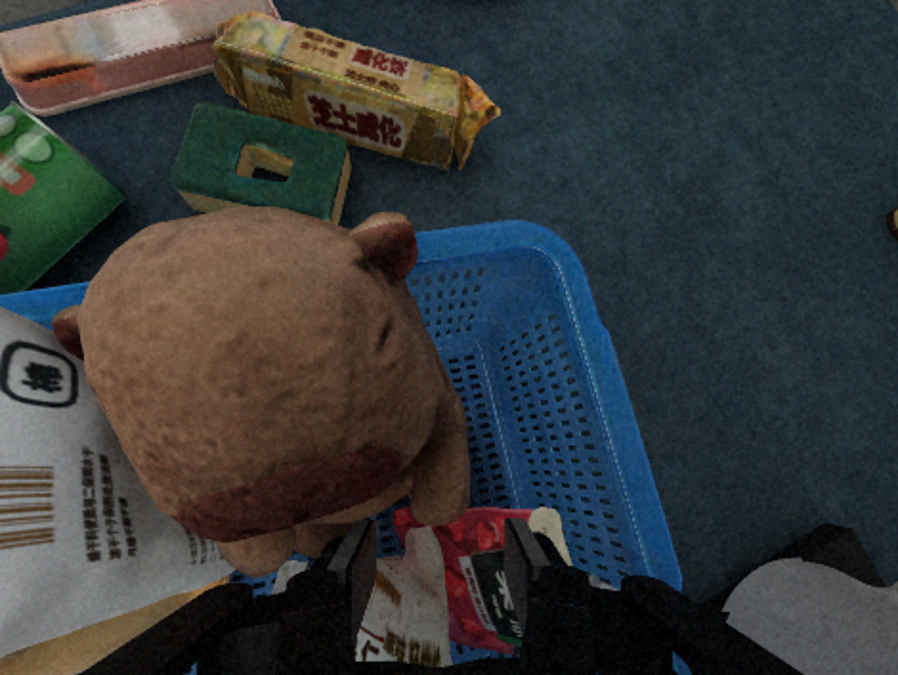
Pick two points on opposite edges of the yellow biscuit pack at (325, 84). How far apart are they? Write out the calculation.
Real size ≈ 18.2 cm
Edge pixels: (215, 51), (479, 131)
Size in pixels = √((479 − 215)² + (131 − 51)²) = 276 px
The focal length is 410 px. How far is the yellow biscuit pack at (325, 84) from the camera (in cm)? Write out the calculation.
Distance from the camera = focal length × real size / size in pixels = 410 × 18.2 / 276 = 27.0 cm
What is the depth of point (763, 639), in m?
0.260
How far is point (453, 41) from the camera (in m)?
0.365
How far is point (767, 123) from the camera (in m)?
0.395
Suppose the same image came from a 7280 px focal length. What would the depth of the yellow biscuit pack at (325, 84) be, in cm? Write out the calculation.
Distance from the camera = focal length × real size / size in pixels = 7280 × 18.2 / 276 = 480.1 cm
